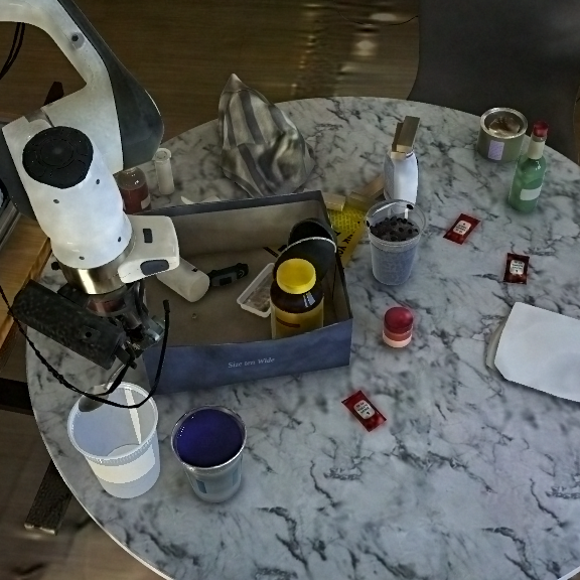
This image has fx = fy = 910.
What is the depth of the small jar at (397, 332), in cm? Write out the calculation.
True size ~ 6.6 cm
Edge pixels: (397, 307), (397, 349)
Apparent size = 349 - 307 = 42 px
Depth = focal length * true size / apparent size = 910 * 6.6 / 42 = 143.0 cm
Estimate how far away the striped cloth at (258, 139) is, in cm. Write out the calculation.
True size ~ 16.2 cm
Edge pixels: (229, 179), (281, 109)
Apparent size = sqrt((281 - 229)**2 + (179 - 109)**2) = 87 px
Depth = focal length * true size / apparent size = 910 * 16.2 / 87 = 169.4 cm
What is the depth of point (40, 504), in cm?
190.8
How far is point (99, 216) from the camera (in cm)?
90.2
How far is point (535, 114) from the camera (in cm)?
221.8
